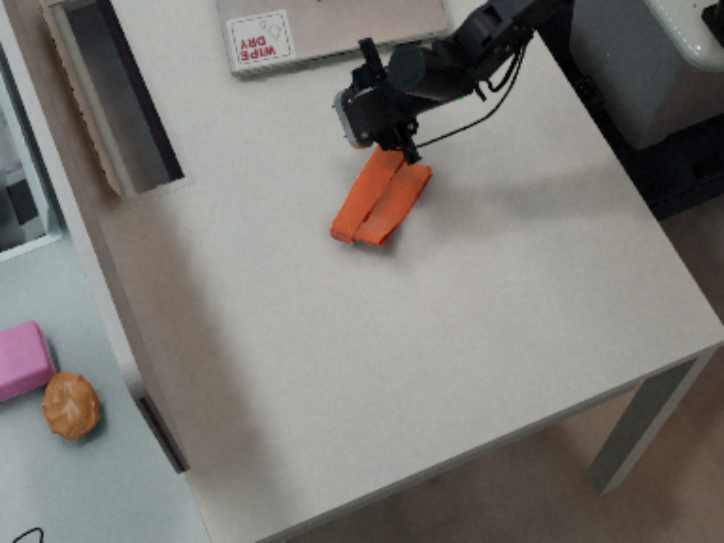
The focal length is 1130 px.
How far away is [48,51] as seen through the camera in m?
1.67

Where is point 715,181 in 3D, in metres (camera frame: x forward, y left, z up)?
(2.277, -0.705, 0.179)

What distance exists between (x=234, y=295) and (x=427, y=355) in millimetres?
267

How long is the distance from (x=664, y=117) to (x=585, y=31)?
0.819 ft

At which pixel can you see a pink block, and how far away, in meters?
(8,362), 1.410 meters

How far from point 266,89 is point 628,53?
821 mm

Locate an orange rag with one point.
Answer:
[370,202]

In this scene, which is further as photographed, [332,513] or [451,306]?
[451,306]

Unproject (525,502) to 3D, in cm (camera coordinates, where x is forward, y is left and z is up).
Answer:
(211.8, -30.4, -43.1)

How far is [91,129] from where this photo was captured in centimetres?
157.3

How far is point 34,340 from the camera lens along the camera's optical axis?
1.42 metres

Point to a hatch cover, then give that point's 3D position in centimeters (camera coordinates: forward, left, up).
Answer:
(102, 129), at (161.3, 37.2, 20.5)

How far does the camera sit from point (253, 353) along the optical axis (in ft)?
4.78

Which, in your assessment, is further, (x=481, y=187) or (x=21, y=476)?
(x=481, y=187)

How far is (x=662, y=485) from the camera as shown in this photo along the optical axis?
2.13 m

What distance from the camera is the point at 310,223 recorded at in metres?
1.54

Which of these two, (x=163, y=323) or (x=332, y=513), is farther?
(x=163, y=323)

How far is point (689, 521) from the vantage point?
2.10 m

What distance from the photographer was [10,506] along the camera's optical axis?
4.515 ft

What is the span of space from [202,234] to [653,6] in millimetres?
754
